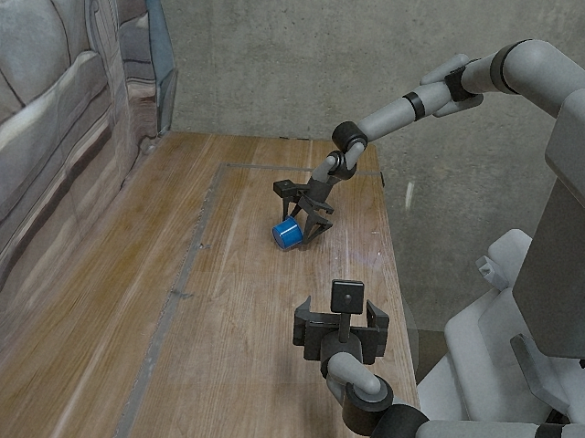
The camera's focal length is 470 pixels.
pixel column 441, row 335 vs the blue container @ column 286, row 240 farther: pixel column 441, row 335
pixel column 133, row 59 camera range: 1.40 metres
depth of pixel column 387, row 153: 1.65 metres
camera-to-pixel column 573, row 80 distance: 0.73 metres
estimated 3D distance, pixel column 133, row 59 to the blue container @ column 286, row 240: 0.76 metres
nearest to cam (pixel column 170, row 189|pixel column 536, row 178): pixel column 170, row 189
spatial distance pixel column 170, row 189 to pixel column 345, row 240: 0.52 metres
